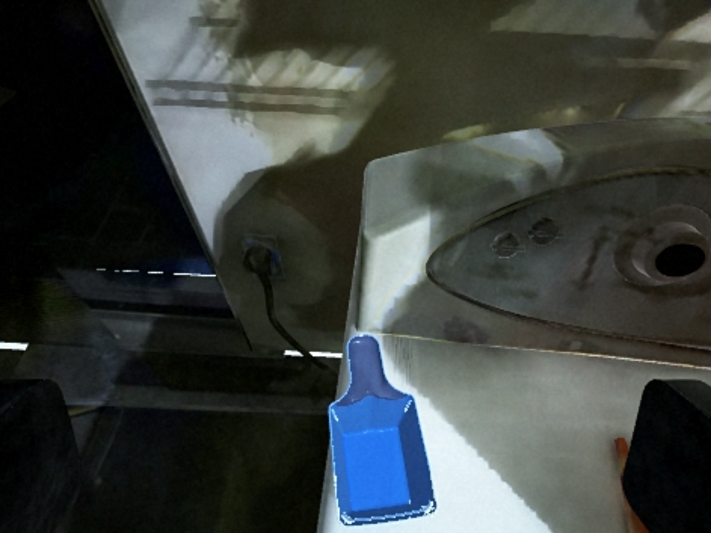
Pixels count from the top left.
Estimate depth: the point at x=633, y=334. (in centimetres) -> Roughly 34.4 cm
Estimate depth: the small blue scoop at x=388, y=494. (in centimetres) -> Roughly 29.7 cm
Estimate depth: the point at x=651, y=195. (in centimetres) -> Roughly 28.7 cm
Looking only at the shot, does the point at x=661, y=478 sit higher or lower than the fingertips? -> Lower
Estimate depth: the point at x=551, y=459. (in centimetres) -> Roughly 31.3 cm
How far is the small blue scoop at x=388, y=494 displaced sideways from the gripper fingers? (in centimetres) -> Right 2.1 cm
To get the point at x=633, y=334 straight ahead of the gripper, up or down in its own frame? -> Down
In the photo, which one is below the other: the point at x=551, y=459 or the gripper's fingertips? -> The point at x=551, y=459
